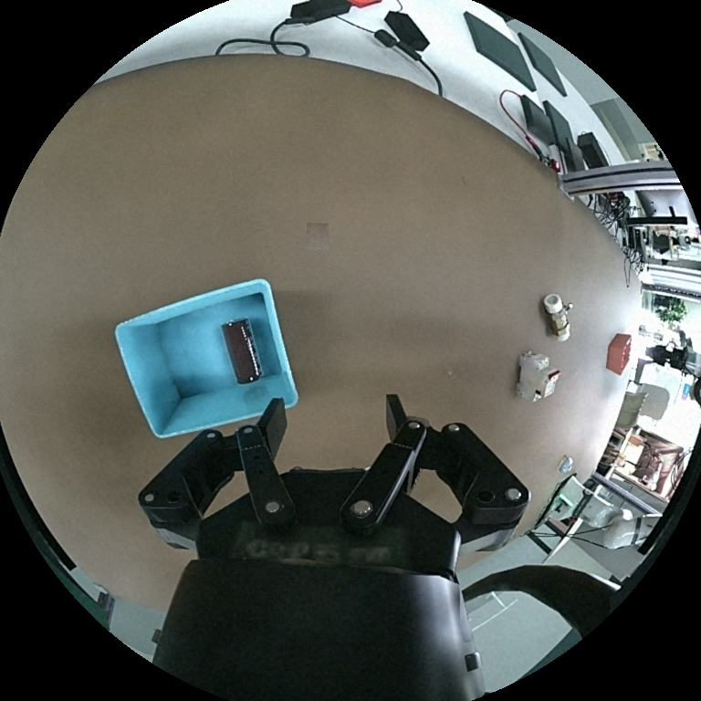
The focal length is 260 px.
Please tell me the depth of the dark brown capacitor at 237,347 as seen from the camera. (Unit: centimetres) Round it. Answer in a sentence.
The camera is separated from the dark brown capacitor at 237,347 by 22 cm.
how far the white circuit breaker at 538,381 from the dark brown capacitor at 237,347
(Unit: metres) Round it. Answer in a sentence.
From the white circuit breaker at 538,381 to the dark brown capacitor at 237,347 it is 0.44 m.
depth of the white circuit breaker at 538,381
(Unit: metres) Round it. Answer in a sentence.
In camera coordinates, the white circuit breaker at 538,381 has a depth of 0.35 m.
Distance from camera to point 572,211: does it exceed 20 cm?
Yes
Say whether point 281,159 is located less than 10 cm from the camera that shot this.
No
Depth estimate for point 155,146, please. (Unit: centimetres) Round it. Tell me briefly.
The z-distance from the camera to point 155,146 is 16 cm.
